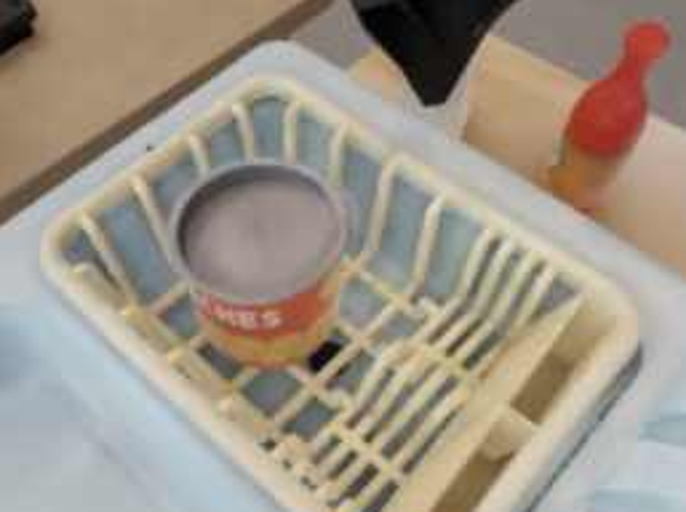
In the real world, the longest dimension of the yellow dish rack at pixel (441, 508) is about 18.3 cm.
In this image, the depth of the yellow dish rack at pixel (441, 508) is roughly 23.6 cm.
